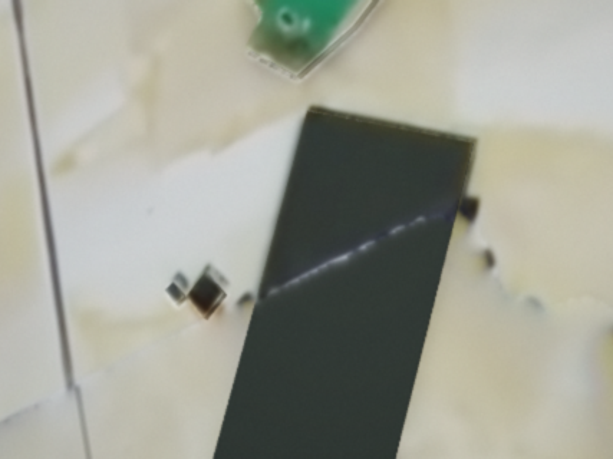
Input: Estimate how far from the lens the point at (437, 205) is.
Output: Around 29.3 inches
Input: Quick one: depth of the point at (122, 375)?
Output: Around 30.6 inches
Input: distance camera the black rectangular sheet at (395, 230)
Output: Around 29.5 inches
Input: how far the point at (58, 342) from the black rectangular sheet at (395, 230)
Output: Around 5.2 inches
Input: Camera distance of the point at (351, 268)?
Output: Around 29.6 inches
